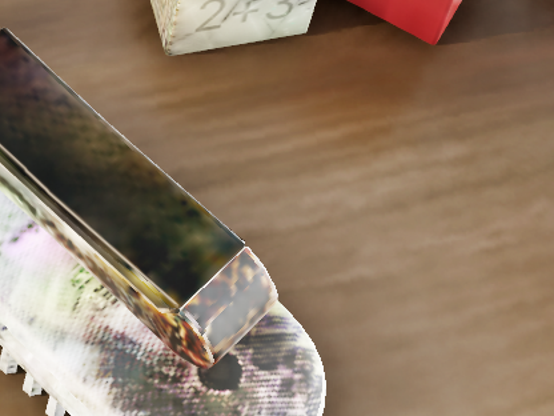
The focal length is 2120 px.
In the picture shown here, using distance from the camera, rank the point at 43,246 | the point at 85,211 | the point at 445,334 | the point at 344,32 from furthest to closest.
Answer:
the point at 344,32
the point at 445,334
the point at 43,246
the point at 85,211

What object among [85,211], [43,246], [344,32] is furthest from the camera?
[344,32]

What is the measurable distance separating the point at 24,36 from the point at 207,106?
0.039m

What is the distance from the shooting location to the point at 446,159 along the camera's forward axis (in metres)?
0.421

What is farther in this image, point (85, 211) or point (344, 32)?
point (344, 32)

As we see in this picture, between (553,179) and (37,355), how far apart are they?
11.8 cm

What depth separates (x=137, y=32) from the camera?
0.424 m

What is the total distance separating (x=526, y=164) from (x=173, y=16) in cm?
7.7

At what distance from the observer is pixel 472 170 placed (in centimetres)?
42.0

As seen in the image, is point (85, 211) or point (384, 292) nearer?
point (85, 211)

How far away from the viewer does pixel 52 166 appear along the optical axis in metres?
0.338

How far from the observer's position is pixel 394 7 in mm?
427

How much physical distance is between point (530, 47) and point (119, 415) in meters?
0.130

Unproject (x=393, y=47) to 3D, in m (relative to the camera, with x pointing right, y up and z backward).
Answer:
(0.024, 0.033, -0.430)

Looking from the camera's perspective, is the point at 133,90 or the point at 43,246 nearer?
the point at 43,246

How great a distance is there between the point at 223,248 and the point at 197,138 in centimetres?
8.4

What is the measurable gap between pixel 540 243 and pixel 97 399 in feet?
0.340

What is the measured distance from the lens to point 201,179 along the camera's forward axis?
411 mm

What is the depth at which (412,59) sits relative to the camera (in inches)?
16.92

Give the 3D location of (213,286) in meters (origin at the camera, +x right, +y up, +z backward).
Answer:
(-0.010, -0.012, -0.332)

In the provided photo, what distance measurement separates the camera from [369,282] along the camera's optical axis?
40.7 centimetres

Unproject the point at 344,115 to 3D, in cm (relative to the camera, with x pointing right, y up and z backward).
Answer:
(1.3, 1.8, -42.2)

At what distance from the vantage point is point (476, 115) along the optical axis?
16.77 inches
